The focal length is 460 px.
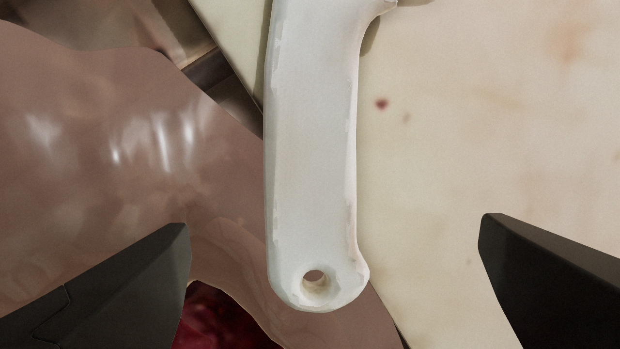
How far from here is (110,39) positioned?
181 millimetres

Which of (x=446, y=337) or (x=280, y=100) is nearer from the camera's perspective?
(x=280, y=100)

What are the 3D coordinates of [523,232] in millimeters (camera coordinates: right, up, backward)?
(44, -12, -95)

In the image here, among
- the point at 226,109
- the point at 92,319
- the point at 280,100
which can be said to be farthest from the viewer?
the point at 226,109

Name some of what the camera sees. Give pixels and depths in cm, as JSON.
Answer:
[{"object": "large knife", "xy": [296, 166], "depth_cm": 16.0}]

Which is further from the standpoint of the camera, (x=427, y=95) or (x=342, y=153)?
(x=427, y=95)

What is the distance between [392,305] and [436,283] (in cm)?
2.2

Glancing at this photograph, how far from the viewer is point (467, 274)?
0.674ft

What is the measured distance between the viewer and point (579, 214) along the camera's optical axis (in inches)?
8.06

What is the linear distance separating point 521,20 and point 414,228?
0.305 feet

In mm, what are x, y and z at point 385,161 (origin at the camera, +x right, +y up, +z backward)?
(31, 5, -187)

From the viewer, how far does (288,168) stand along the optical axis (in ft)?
0.523

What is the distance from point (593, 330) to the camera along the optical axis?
0.247 feet

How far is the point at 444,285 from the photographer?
0.674 feet

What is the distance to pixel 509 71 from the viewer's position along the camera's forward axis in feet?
0.603

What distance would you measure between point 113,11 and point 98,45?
15 millimetres

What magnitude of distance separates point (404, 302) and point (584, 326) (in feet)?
0.433

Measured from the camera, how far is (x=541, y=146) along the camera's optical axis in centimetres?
19.4
